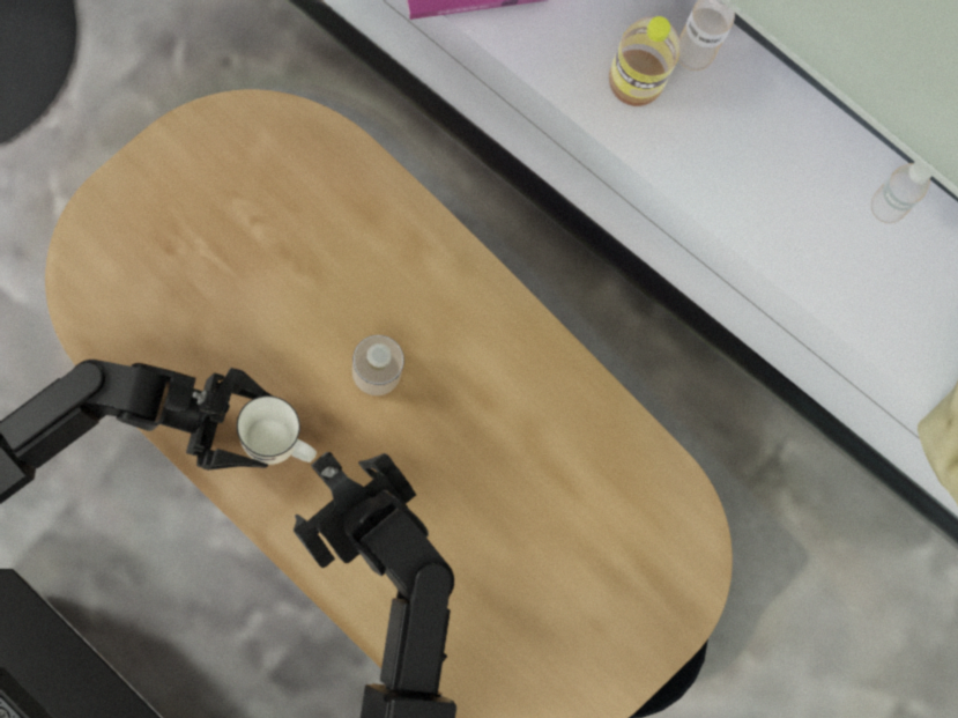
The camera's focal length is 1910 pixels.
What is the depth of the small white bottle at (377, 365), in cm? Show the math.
Real span ≈ 6.7 cm
Endpoints: (352, 365), (403, 365)
Span in the image = 403 − 352 = 51 px
Depth = focal length × real span / span in the image = 1910 × 6.7 / 51 = 250.9 cm
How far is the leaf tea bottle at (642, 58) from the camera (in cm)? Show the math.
Real span ≈ 8.5 cm
Endpoints: (618, 47), (671, 73)
Span in the image = √((671 − 618)² + (73 − 47)²) = 59 px
Depth = focal length × real span / span in the image = 1910 × 8.5 / 59 = 275.2 cm
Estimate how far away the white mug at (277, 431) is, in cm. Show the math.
Real span ≈ 7.9 cm
Endpoints: (243, 449), (299, 421)
Span in the image = √((299 − 243)² + (449 − 421)²) = 63 px
Depth = focal length × real span / span in the image = 1910 × 7.9 / 63 = 239.5 cm
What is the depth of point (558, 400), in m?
2.659
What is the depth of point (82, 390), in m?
2.405
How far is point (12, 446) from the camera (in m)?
2.399
